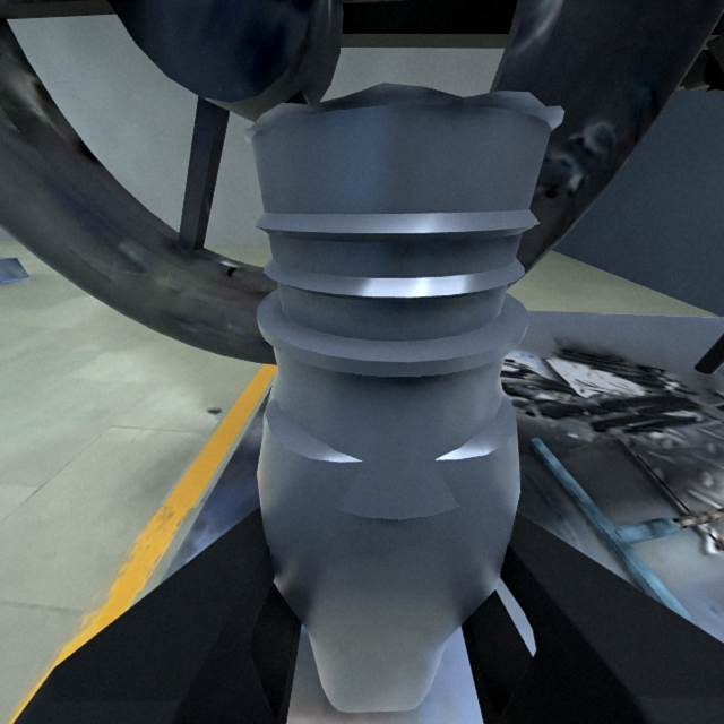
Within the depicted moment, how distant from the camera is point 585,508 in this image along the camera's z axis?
0.23 m

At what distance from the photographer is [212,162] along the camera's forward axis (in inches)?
9.13

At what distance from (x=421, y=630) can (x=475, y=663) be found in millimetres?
21

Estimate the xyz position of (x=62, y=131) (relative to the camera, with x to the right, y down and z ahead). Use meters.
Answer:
(-0.264, -0.203, 0.229)

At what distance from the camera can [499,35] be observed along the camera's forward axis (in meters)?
0.23

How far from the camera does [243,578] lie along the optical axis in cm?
4.5

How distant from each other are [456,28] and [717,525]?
1.607 feet

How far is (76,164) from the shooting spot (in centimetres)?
23.4

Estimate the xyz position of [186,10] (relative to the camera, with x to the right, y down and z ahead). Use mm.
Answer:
(-105, -209, 154)

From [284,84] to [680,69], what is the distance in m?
0.25

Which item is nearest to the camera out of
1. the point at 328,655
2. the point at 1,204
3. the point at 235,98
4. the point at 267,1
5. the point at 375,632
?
the point at 375,632

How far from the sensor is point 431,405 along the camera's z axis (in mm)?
34

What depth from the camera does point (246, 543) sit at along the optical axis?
0.05 m

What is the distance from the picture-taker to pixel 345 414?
3.6 centimetres

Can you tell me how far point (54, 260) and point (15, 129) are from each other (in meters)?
0.10

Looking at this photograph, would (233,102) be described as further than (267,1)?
Yes

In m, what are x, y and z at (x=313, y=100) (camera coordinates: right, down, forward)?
(-0.042, -0.230, 0.227)

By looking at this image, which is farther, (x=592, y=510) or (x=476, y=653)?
(x=592, y=510)

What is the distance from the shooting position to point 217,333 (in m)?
0.28

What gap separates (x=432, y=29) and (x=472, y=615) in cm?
40.0

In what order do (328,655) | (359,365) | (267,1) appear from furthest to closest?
1. (267,1)
2. (328,655)
3. (359,365)

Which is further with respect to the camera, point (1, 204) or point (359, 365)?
point (1, 204)

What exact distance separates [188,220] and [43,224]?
11.7cm
